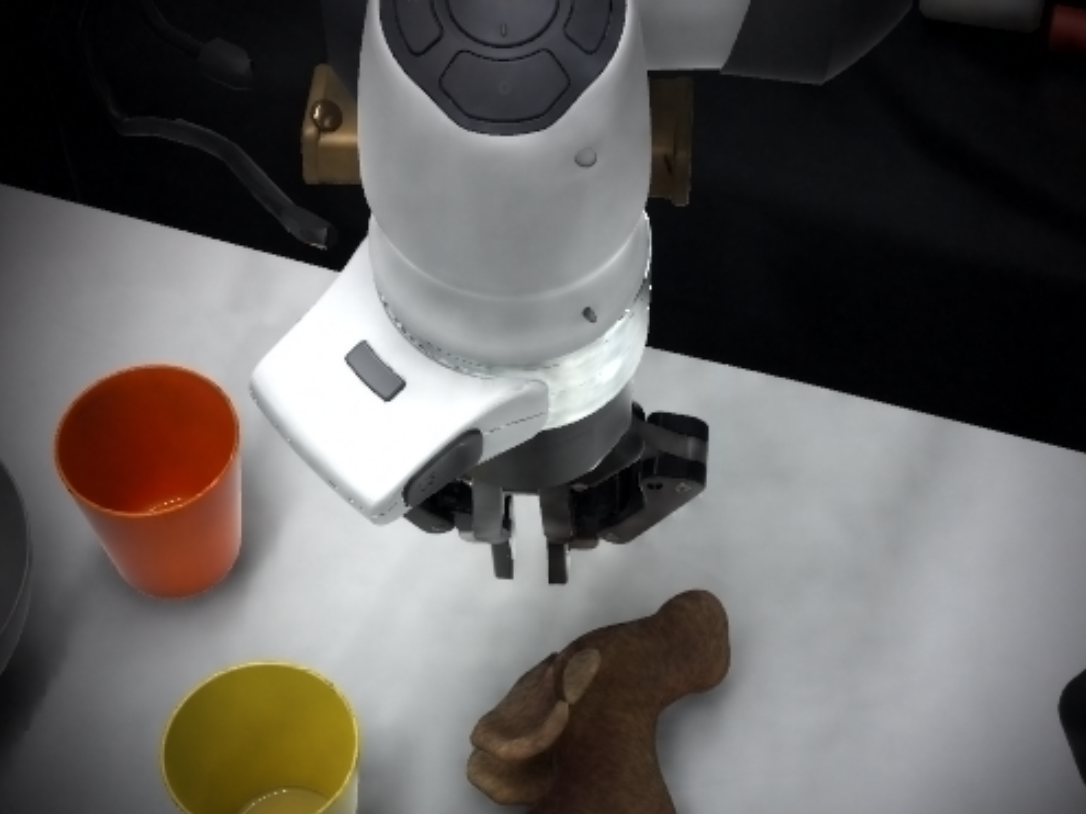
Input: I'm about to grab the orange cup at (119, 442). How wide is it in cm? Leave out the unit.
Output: 7.3
